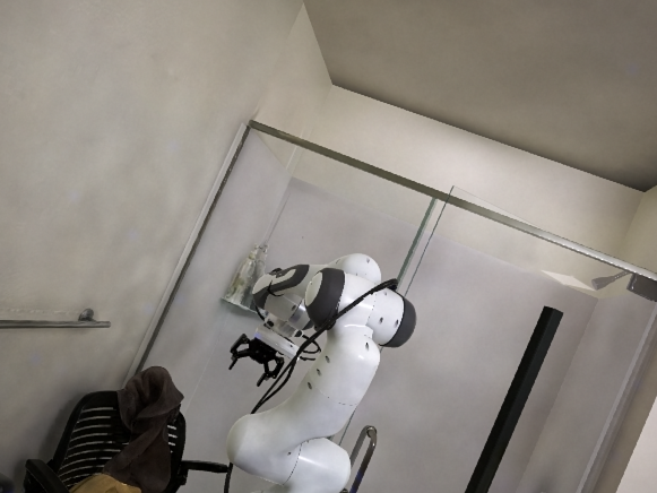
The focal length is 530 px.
camera to the surface at <282, 434> distance pls
Report lengths in centimetres. Number only.
=> 95
Camera distance of the surface at <655, 178>? Report lengths in centimetres. Number only.
=> 224
i need the depth for the surface at <72, 178>
Report lengths in centimetres. Number only.
=> 125
Guess how far the surface at <637, 145> is from the lens. Report lengths in centimetres. Number only.
=> 204
From the camera, how far is the surface at <1, 439>? Report lengths in centimetres. Number only.
=> 137
Camera-to-surface at <153, 91> range? Report lengths in centimetres. Number only.
=> 141
Checking: how far is the surface at <470, 181> from the surface at <153, 91>? Report lengths in centimetres. Number only.
=> 162
does the camera sit more than 300 centimetres from the surface at <470, 181>
True or false?
=> False
